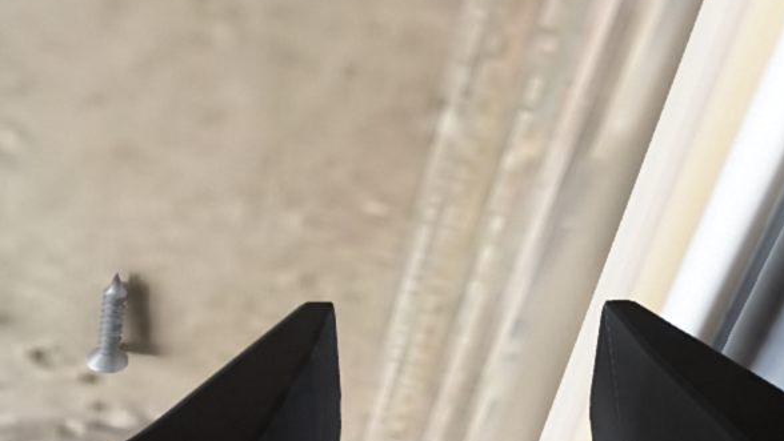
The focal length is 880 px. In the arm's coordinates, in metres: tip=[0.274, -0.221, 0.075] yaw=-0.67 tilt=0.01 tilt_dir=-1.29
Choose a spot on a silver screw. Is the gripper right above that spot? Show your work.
Silver screw: pixel (106, 361)
Spot straight below the gripper: (446, 96)
Error right in the picture: about -0.063 m
Error up in the picture: about -0.048 m
Picture right, in the arm's axes = (cos(yaw), sin(yaw)) = (cos(-0.67), sin(-0.67)) = (0.784, -0.621)
Picture up, in the arm's axes = (-sin(yaw), cos(yaw)) = (0.621, 0.784)
Move = error right * picture right + error up * picture up = -0.063 * (0.784, -0.621) + (-0.048) * (0.621, 0.784) = (-0.079, 0.001) m
New position = tip + move = (0.274, -0.221) + (-0.079, 0.001) = (0.195, -0.220) m
Length of the move = sqrt((-0.079)^2 + 0.001^2) = 0.079 m
Lined up (within 0.02 m)? 0.079 >= 0.02, so no
